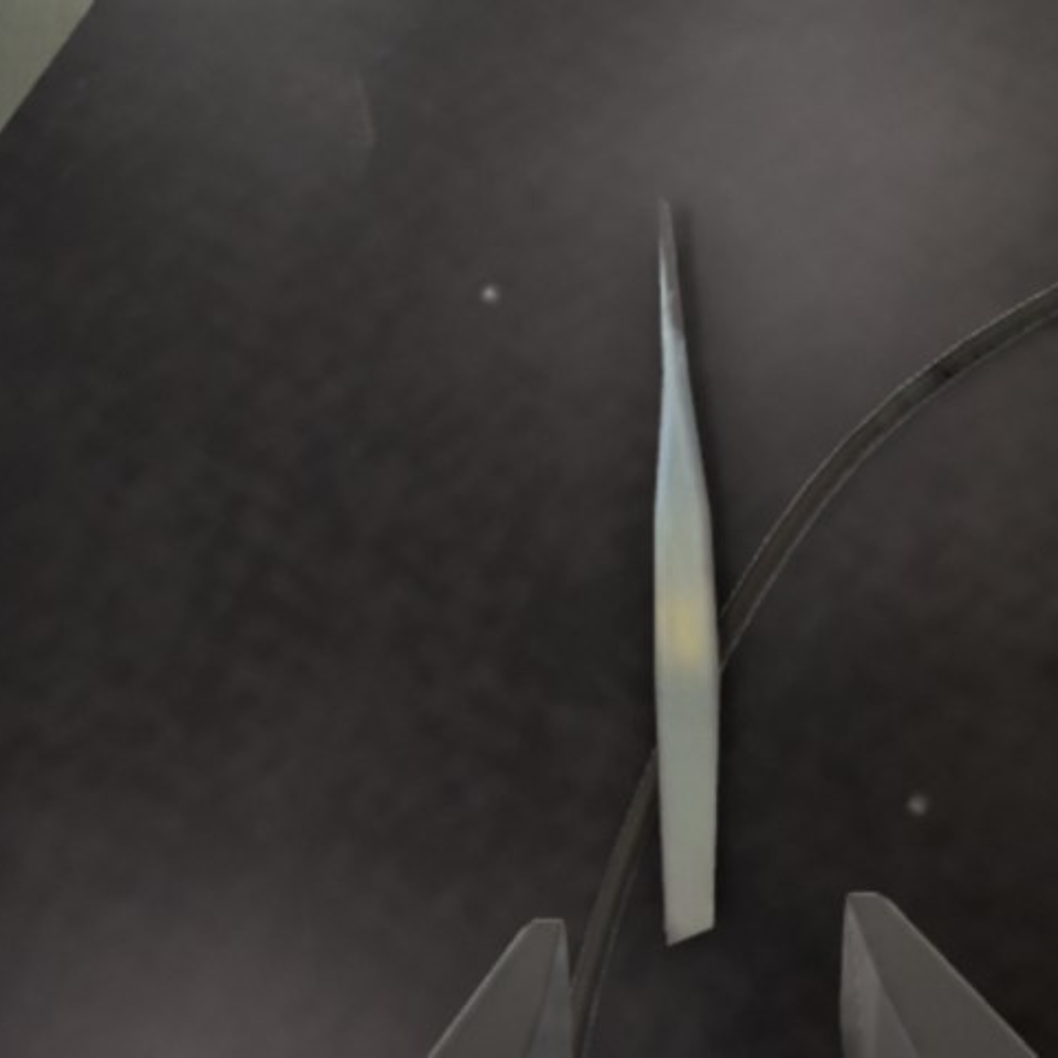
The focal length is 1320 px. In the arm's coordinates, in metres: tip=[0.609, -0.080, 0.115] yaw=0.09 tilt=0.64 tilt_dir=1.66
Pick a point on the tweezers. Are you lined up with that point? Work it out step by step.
Tweezers: pixel (675, 549)
Spot straight below the gripper: (693, 905)
Gap right in the picture ≈ -0.002 m
Gap up in the picture ≈ 0.046 m
Picture right, in the arm's axes = (cos(yaw), sin(yaw)) = (cos(0.09), sin(0.09)) = (0.996, 0.090)
Picture up, in the arm's axes = (-sin(yaw), cos(yaw)) = (-0.090, 0.996)
Move = gap right · picture right + gap up · picture up = -0.002 · (0.996, 0.090) + 0.046 · (-0.090, 0.996) = (-0.006, 0.046) m
Goal = tip + move = (0.609, -0.080) + (-0.006, 0.046) = (0.603, -0.034) m
Distance to move = √((-0.006)² + 0.046²) = 0.046 m
Lined up (within 0.02 m)? 0.046 ≥ 0.02, so no
